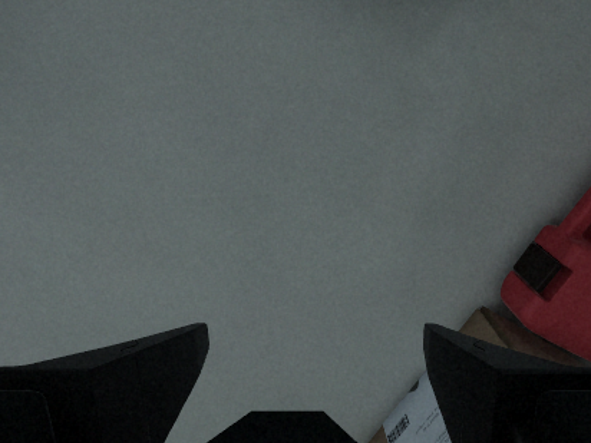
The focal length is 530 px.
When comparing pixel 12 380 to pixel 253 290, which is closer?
pixel 12 380

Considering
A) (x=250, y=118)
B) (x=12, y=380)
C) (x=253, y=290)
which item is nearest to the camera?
(x=12, y=380)

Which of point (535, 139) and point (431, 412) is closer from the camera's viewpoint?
point (535, 139)

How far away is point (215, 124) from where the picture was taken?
454 millimetres

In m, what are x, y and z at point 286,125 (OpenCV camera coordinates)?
(-0.006, -0.081, 0.458)

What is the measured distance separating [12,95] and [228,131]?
0.163 m

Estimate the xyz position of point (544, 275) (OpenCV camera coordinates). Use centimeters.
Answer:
(23.1, 5.1, 46.8)

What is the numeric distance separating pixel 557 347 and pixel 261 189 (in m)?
0.375

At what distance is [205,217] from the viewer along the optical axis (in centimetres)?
48.3

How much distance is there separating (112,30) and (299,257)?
0.786ft

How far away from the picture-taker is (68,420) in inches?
5.21

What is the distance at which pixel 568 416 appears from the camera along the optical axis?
0.102 meters

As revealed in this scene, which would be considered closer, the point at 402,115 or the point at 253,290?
the point at 402,115

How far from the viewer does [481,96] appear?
45.9 cm

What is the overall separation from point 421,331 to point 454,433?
1.323 ft

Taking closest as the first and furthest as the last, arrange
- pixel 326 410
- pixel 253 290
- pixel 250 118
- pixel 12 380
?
pixel 12 380 → pixel 250 118 → pixel 253 290 → pixel 326 410

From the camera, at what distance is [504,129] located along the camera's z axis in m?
0.470

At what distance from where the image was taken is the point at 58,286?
1.631 ft

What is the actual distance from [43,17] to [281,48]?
0.572 feet

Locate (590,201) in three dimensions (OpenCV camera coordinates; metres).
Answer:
(0.273, -0.019, 0.465)

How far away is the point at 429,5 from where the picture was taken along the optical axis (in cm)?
43.0

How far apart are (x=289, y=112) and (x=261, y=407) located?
31.1 centimetres

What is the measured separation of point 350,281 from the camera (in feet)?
1.692
